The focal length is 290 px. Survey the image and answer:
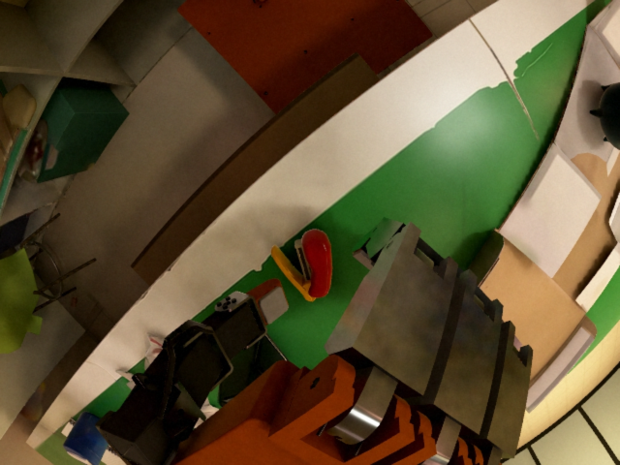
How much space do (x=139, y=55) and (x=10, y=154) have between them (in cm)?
70.2

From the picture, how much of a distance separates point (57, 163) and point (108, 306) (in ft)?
3.216

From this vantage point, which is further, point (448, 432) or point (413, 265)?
point (413, 265)

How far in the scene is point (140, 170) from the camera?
1.152 metres

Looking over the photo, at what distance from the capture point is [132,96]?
1031 millimetres

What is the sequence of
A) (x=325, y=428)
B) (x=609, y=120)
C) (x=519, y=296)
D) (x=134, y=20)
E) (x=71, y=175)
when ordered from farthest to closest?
(x=71, y=175), (x=134, y=20), (x=519, y=296), (x=609, y=120), (x=325, y=428)

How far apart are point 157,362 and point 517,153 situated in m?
0.347

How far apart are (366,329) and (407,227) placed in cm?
5.3

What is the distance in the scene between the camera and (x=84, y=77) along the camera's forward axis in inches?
26.43

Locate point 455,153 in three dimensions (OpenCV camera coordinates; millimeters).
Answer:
(130, -70, 225)

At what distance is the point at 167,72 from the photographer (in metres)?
1.006

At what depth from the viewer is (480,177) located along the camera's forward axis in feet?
0.762

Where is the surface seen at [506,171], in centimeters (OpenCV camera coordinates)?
(19.2, -5.9, 23.0)

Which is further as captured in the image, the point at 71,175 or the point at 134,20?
the point at 71,175

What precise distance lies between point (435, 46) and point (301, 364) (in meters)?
0.350

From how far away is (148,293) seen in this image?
270 mm

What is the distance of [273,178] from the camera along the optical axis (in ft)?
0.761

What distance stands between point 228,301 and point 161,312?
0.449 feet

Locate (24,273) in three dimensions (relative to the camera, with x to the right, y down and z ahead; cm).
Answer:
(-135.8, 19.6, 86.2)

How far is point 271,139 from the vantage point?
0.360 m

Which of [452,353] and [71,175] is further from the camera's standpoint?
[71,175]

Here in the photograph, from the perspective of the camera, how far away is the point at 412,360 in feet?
0.268

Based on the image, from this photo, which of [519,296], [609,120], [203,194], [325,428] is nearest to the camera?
[325,428]
